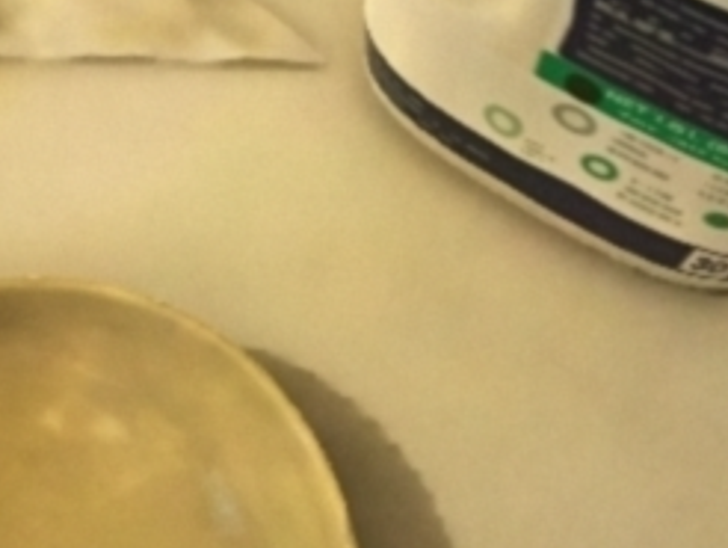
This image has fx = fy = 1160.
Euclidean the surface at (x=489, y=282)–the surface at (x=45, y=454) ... 125mm
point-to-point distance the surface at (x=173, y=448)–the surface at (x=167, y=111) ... 100mm
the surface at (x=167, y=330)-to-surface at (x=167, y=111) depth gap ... 68mm
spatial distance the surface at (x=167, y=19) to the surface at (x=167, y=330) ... 114mm
